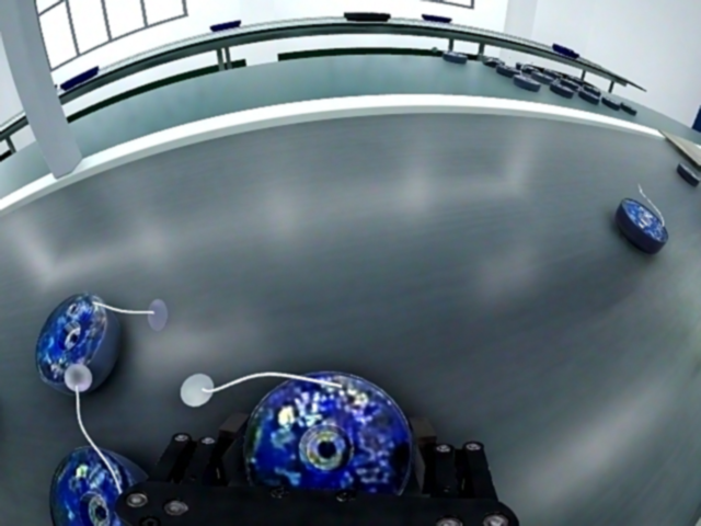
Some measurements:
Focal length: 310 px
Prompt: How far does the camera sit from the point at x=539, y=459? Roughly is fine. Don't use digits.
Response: Eleven centimetres

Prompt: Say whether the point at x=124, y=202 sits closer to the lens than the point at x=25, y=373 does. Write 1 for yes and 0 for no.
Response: 0

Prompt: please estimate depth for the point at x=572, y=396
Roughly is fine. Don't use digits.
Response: Thirteen centimetres

